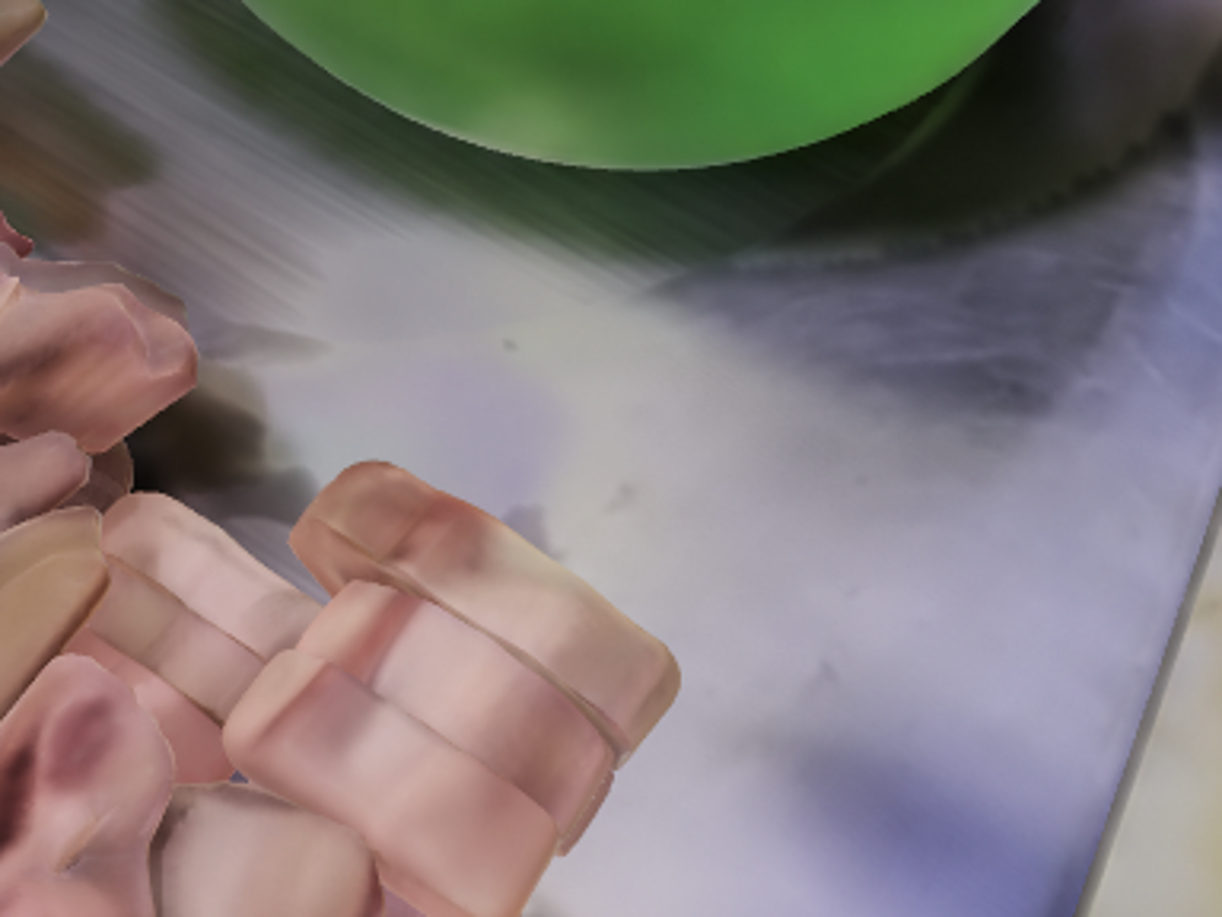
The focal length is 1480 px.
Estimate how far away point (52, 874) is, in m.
0.21
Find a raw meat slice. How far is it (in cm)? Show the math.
Position in the image: (488, 587)
Opposite edges: (315, 496), (667, 713)
Size in pixels = √((667 − 315)² + (713 − 496)²) = 414 px
Real size ≈ 6.8 cm
Distance from the camera = focal length × real size ÷ size in pixels = 1480 × 6.8 ÷ 414 = 24.3 cm
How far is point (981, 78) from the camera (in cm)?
40.0
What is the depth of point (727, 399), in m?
0.34
